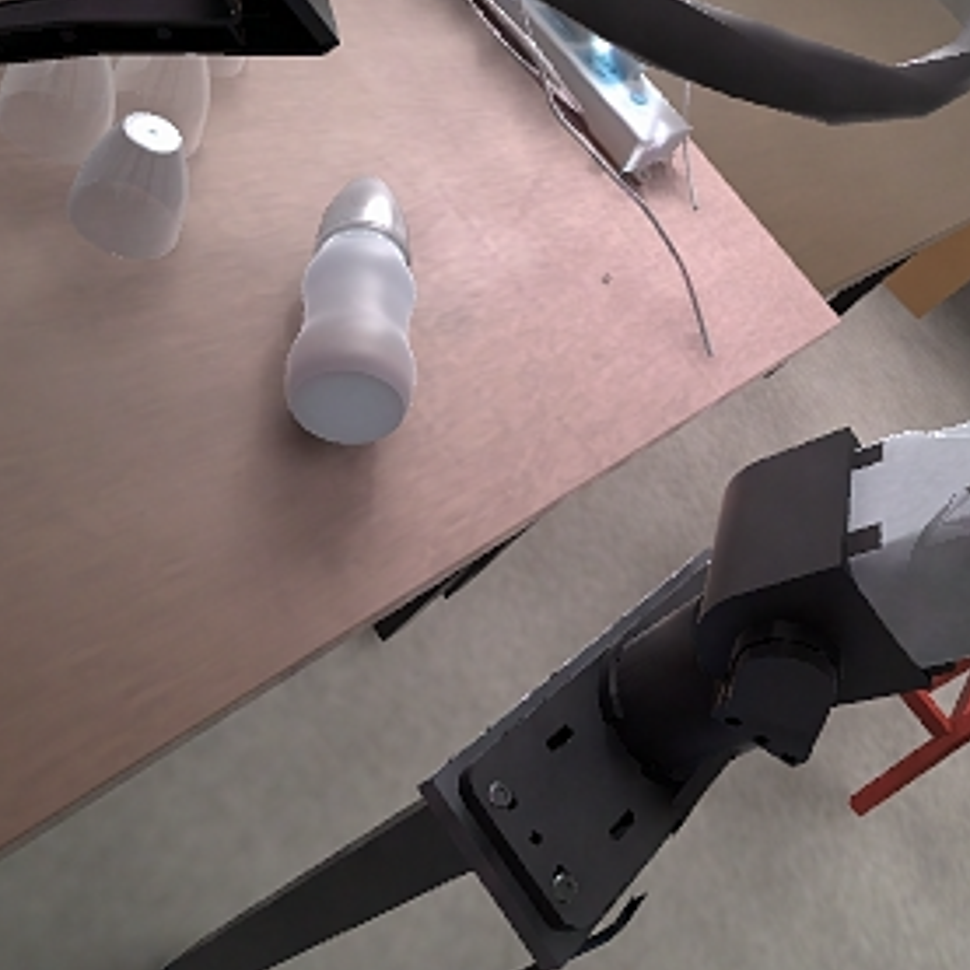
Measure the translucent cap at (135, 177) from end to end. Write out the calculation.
Actual size ≈ 6.0 cm
Edges: (110, 254), (156, 116)
Size in pixels = √((156 − 110)² + (254 − 116)²) = 145 px
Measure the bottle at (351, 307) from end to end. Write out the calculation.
Actual size ≈ 9.8 cm
Edges: (351, 227), (351, 443)
Size in pixels = 443 − 227 = 216 px
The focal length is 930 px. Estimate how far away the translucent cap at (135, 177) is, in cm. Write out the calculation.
Depth = focal length × actual size ÷ size in pixels = 930 × 6.0 ÷ 145 = 38.5 cm
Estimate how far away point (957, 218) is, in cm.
105.5
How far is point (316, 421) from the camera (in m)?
0.378
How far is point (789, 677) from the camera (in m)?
0.292
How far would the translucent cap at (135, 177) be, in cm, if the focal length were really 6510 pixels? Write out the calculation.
Depth = focal length × actual size ÷ size in pixels = 6510 × 6.0 ÷ 145 = 269.4 cm
